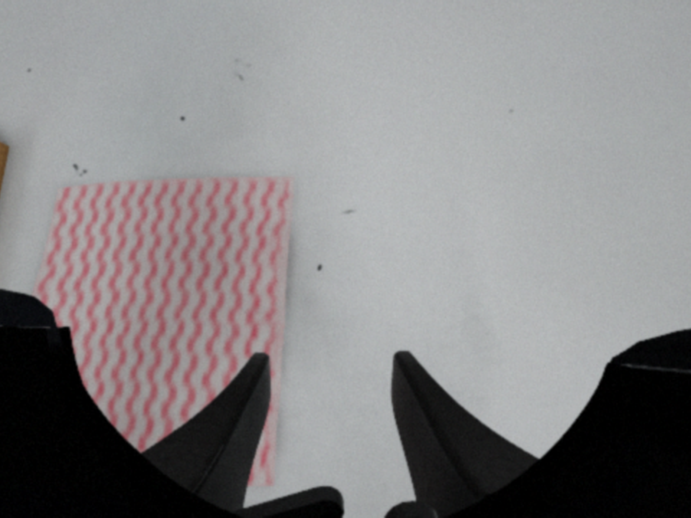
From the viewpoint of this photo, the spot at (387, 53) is 29.2 centimeters away.
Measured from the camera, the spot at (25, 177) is 29.5 centimeters away.
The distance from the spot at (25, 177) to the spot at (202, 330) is 23.9 centimeters.
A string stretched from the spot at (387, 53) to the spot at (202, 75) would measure 17.4 centimeters.
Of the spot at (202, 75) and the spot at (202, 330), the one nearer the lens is the spot at (202, 330).
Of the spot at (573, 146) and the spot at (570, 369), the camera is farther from the spot at (573, 146).
